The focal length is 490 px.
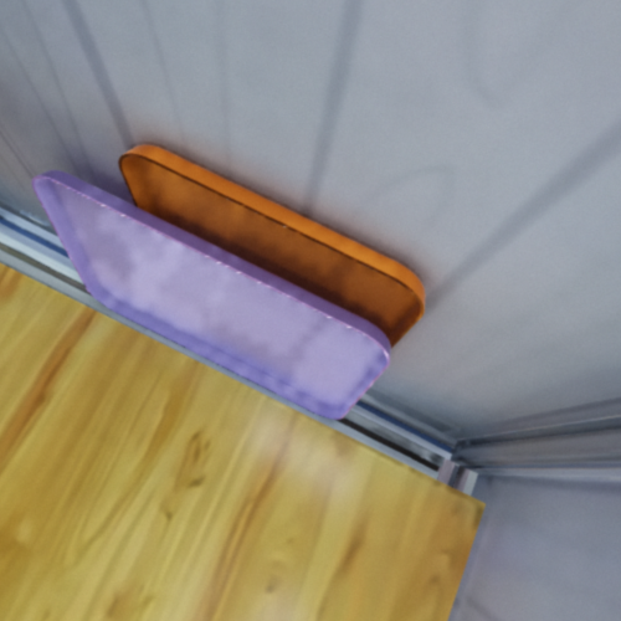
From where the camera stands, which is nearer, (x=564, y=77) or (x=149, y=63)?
(x=564, y=77)

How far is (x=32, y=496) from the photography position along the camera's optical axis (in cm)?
45.5

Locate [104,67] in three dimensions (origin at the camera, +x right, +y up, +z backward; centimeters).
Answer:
(-10.7, 12.6, -25.9)

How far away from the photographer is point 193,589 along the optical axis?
0.443 metres

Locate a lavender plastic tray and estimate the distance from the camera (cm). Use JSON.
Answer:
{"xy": [205, 316], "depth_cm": 46.4}

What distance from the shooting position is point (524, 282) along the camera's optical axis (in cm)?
25.6

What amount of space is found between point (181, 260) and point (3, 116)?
16.8 centimetres

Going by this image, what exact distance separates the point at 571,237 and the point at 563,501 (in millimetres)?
276

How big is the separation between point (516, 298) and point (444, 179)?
0.094 meters

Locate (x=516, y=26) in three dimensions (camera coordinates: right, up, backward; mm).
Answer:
(60, 83, -147)

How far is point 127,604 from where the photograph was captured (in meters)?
0.435

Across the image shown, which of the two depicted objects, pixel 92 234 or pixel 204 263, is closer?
pixel 204 263

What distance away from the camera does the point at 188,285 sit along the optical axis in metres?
0.424

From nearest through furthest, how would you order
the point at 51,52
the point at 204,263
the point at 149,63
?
the point at 149,63
the point at 51,52
the point at 204,263

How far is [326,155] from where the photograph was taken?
239 mm

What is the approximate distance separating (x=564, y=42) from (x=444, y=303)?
0.186m

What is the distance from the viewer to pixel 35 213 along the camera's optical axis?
1.885 feet

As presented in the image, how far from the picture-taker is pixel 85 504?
0.457 m
